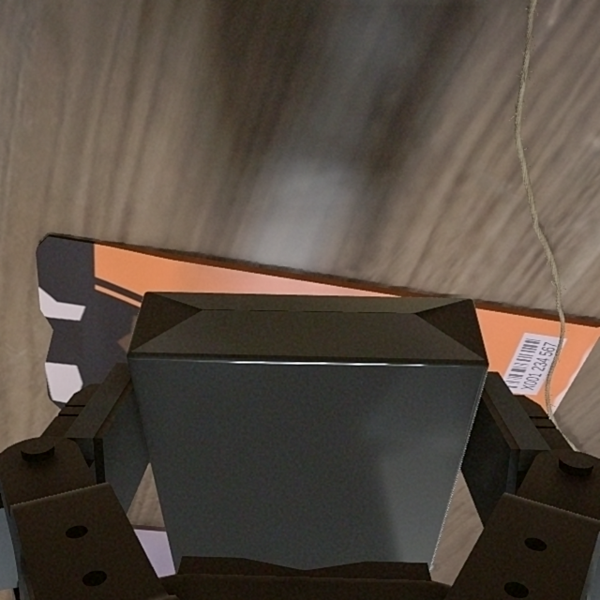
Compared with point <337, 134>, is point <481, 570> closer to the camera? Reply YES or NO.

YES

which one closer to camera, point <566, 157> or point <541, 527>?

point <541, 527>

For the log: distance between point <498, 587> and point <337, 134>? [cm] No need to be exact.

17 cm

How far does the camera sit from point <498, 587>? [cm] No need to be exact.

7 cm

What's the 3D distance point <566, 157> to point <541, 527>? [cm] No need to be exact.

17 cm

Tell me by how much point <174, 80> is farther from the camera than point <219, 314>. [cm] No need to be exact.

8 cm

what's the real distance point <174, 80> to point <481, 570>
[cm] No need to be exact.

18 cm

